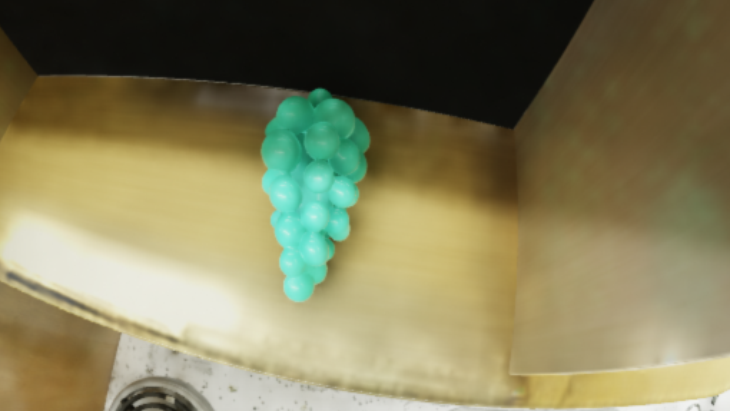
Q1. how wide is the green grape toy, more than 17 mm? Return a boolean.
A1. True

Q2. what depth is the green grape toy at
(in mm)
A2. 129 mm

